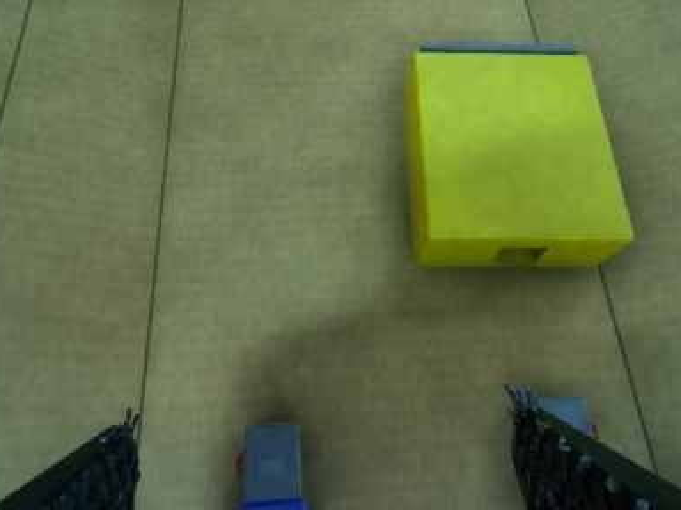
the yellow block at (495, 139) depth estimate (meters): 0.153
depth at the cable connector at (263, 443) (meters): 0.126
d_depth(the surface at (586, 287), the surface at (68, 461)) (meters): 0.082
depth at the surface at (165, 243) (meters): 0.162
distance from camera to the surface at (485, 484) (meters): 0.136
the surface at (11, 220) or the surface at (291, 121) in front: surface at (11, 220)
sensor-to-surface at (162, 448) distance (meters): 0.138
